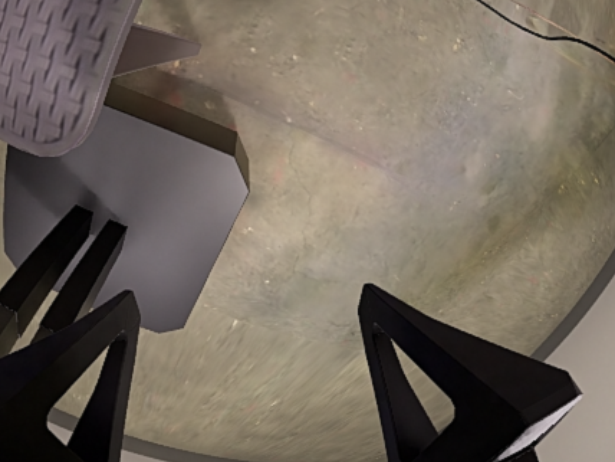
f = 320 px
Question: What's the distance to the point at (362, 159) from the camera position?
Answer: 96.6 cm

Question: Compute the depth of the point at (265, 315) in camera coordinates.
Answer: 123.9 cm

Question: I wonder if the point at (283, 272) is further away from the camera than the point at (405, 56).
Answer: Yes

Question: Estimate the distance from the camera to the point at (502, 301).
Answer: 149.2 cm

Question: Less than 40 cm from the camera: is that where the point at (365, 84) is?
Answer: No

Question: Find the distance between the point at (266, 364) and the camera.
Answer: 141.4 cm

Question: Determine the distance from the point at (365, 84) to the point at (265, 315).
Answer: 90.3 cm

